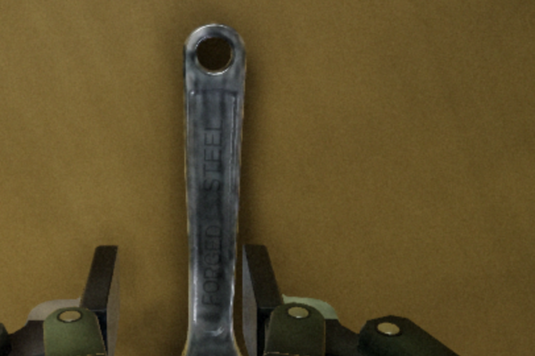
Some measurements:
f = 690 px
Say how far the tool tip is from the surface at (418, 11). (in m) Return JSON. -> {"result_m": 0.098}
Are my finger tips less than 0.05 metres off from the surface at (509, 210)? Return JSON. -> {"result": false}
